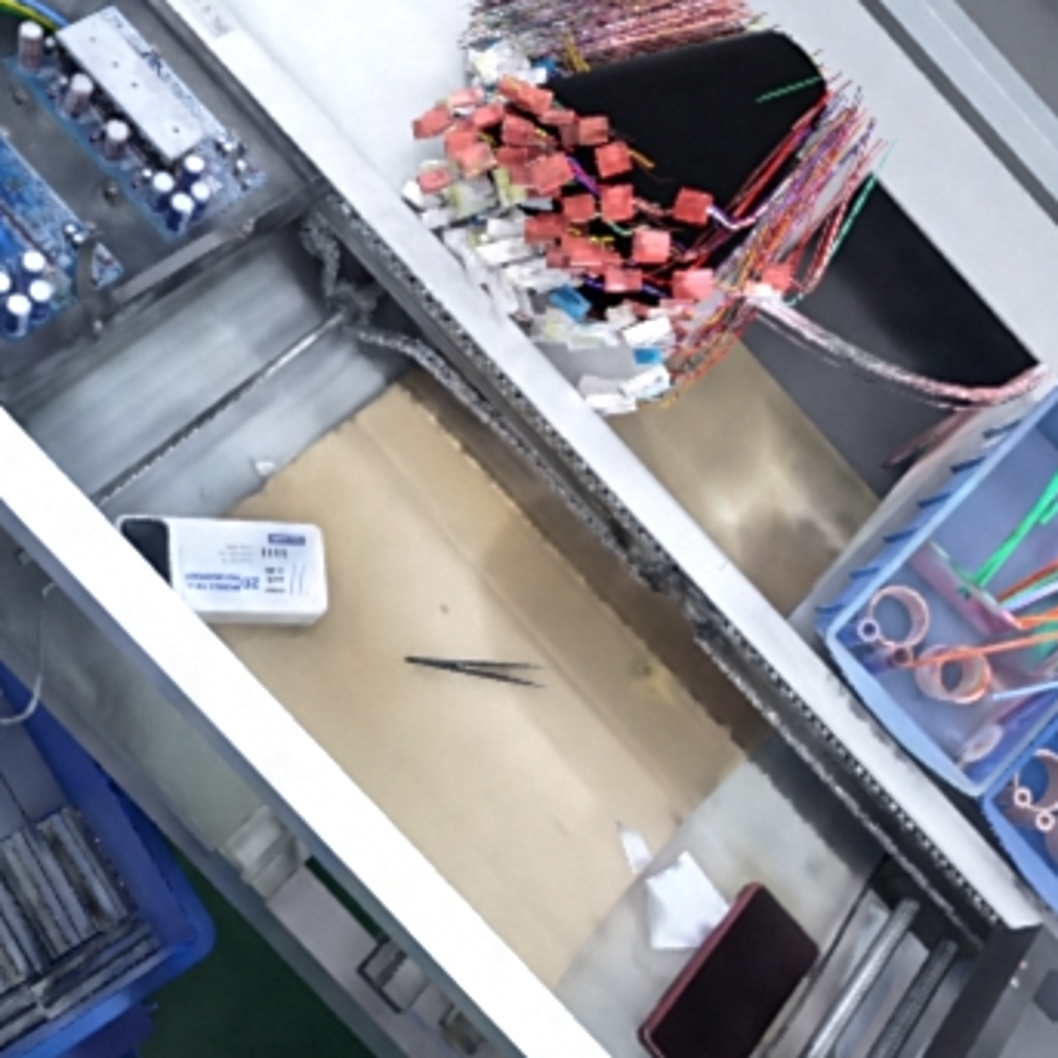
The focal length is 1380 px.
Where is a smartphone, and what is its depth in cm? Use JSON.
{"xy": [754, 988], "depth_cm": 103.5}
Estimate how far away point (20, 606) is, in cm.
92.1
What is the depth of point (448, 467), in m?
1.087
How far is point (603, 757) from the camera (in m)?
1.059
